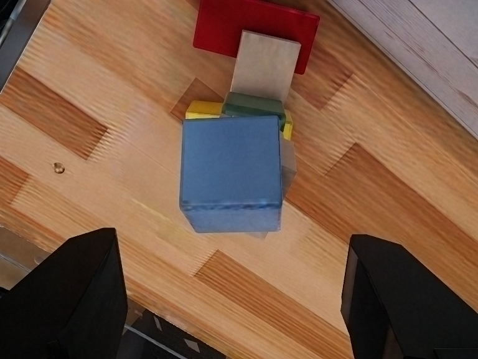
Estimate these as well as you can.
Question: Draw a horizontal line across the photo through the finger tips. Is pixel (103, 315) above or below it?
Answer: below

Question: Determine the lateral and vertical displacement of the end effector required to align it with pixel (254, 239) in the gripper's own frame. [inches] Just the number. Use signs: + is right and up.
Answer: +0.5, -4.2

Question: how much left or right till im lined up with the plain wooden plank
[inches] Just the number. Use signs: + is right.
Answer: +0.6

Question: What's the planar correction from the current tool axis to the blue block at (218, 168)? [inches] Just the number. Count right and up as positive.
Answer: -0.2, +0.5

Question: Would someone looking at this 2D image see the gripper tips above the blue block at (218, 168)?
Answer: no

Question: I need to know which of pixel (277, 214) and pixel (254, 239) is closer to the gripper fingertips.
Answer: pixel (277, 214)

